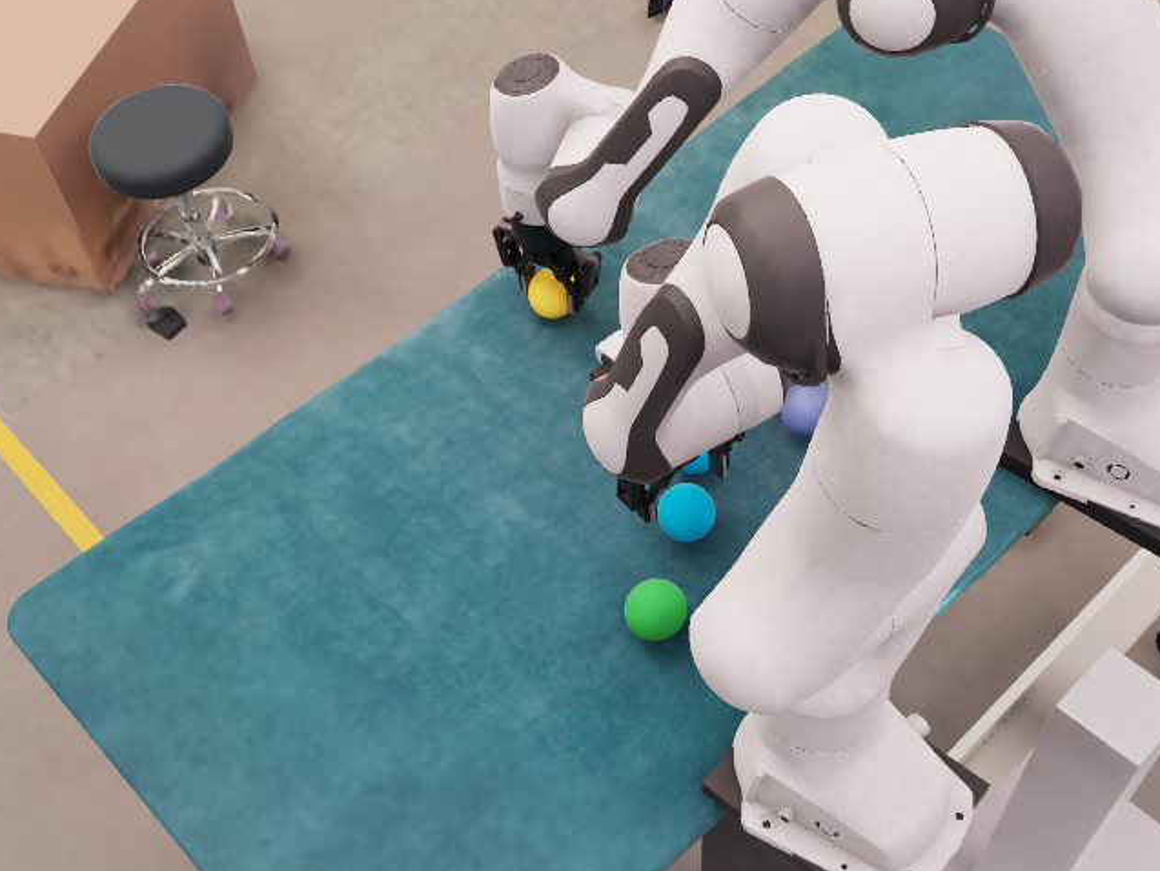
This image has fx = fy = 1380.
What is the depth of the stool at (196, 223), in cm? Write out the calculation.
True span ≈ 44.8 cm
Edge pixels: (154, 85), (224, 315)
Span in pixels = √((224 - 154)² + (315 - 85)²) = 240 px
Distance from the camera = focal length · true span / span in pixels = 1380 · 44.8 / 240 = 257.6 cm
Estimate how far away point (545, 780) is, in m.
1.35
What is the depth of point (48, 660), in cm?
149.7
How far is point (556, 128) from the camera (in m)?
1.42
